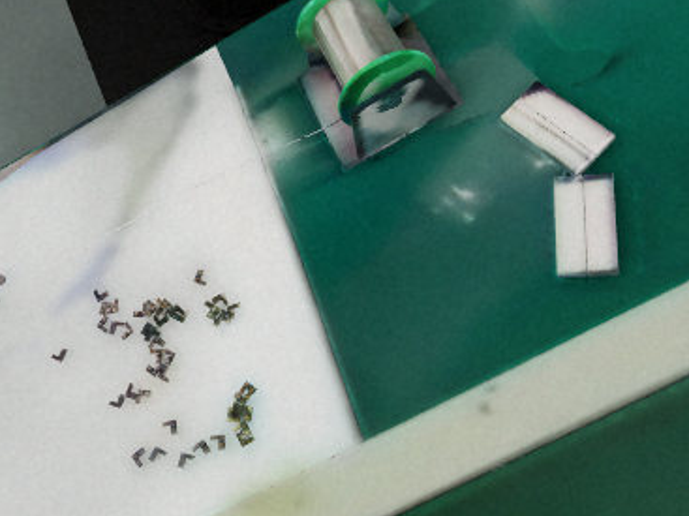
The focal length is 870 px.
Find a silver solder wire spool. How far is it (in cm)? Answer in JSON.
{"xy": [348, 66], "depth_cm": 55.7}
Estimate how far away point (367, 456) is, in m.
0.539
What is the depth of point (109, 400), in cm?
60.7
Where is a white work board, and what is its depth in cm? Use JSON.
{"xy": [64, 511], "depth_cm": 58.9}
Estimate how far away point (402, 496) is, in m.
0.525
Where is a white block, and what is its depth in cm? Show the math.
Location: (547, 134)
Opposite edges: (518, 99), (596, 157)
Apparent span = √((596 − 518)² + (157 − 99)²) = 97 px
Actual span ≈ 6.6 cm
Depth = focal length × actual span / apparent span = 870 × 6.6 / 97 = 59.2 cm
